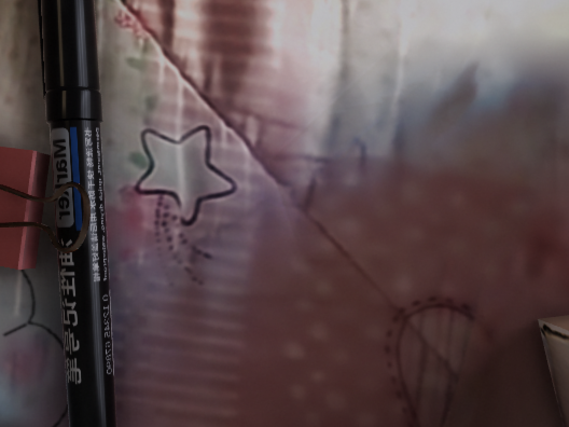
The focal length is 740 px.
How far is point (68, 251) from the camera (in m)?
0.193
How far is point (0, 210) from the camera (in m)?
0.204
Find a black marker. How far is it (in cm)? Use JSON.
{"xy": [85, 339], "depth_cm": 20.1}
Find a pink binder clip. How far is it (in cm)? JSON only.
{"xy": [12, 226], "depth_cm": 20.1}
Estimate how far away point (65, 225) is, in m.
0.199
